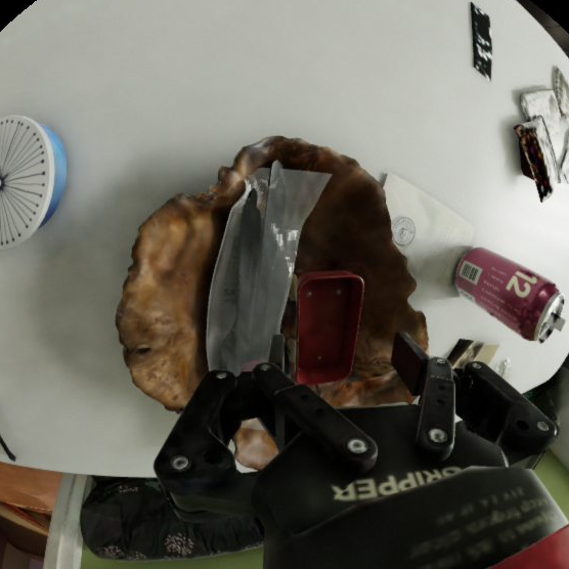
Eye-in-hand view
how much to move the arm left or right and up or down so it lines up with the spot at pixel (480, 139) 17.7 centimeters to the right and 18.3 centimeters up
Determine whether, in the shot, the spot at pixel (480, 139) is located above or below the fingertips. above
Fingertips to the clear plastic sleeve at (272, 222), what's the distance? about 8.8 centimeters
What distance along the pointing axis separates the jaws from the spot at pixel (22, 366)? about 2.2 centimeters
